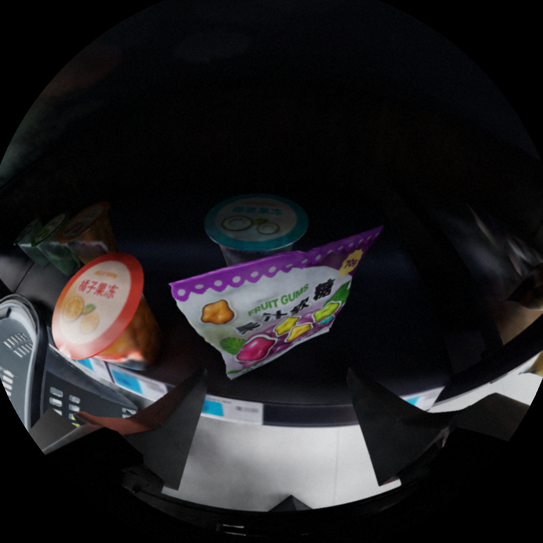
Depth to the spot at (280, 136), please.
0.286 metres
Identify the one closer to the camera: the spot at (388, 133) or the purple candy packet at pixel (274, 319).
the purple candy packet at pixel (274, 319)
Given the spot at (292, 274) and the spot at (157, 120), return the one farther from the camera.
the spot at (157, 120)
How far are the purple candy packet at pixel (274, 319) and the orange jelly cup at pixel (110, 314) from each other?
0.100 metres
